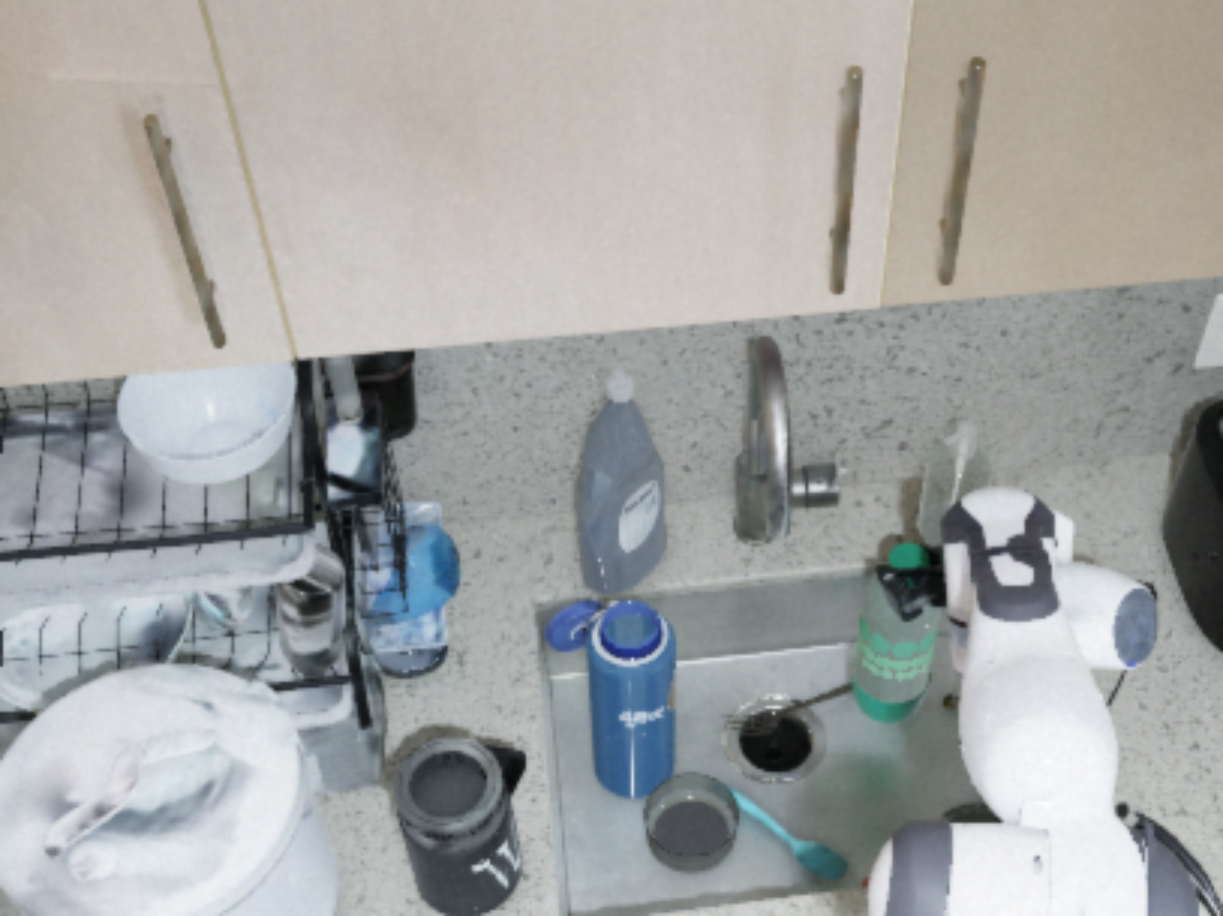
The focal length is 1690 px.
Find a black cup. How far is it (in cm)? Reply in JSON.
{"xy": [470, 860], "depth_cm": 154.9}
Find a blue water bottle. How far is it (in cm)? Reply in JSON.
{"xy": [644, 752], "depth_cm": 181.7}
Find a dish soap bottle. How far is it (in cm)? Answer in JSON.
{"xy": [614, 545], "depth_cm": 181.9}
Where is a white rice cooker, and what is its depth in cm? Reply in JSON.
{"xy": [130, 875], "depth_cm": 138.1}
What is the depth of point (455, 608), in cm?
186.9
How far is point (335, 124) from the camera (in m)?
1.133
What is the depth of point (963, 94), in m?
1.177
